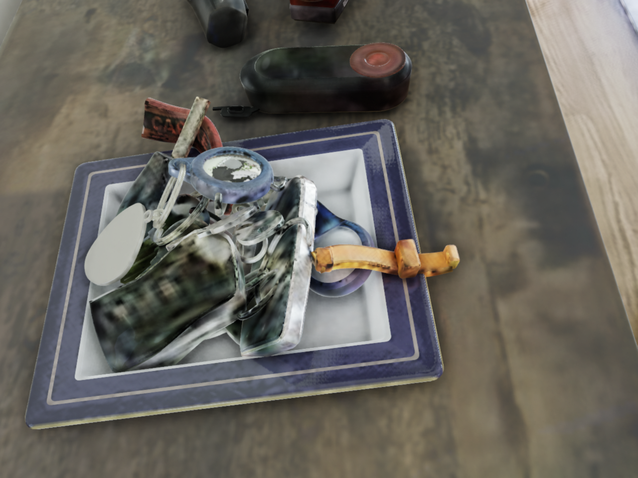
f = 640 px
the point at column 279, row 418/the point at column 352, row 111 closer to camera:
The point at column 279, row 418
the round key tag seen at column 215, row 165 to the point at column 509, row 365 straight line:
15.1 cm
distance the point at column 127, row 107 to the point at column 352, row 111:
14.1 cm
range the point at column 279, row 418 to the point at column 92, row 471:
7.9 cm
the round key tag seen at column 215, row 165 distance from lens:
27.7 cm
